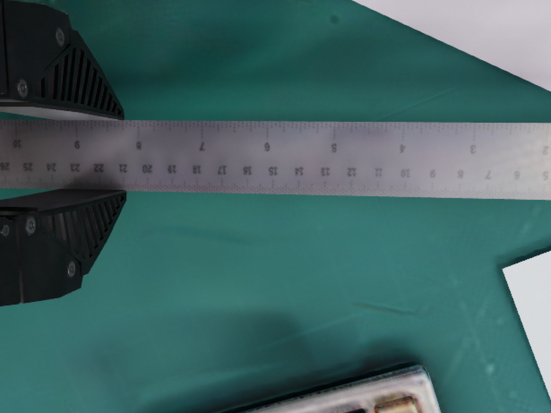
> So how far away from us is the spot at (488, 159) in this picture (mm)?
191 mm
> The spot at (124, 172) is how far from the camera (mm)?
204 mm
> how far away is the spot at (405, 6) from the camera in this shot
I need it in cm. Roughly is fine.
23 cm
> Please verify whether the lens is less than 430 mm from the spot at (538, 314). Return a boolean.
true
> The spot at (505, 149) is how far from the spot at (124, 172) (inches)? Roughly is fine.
6 in
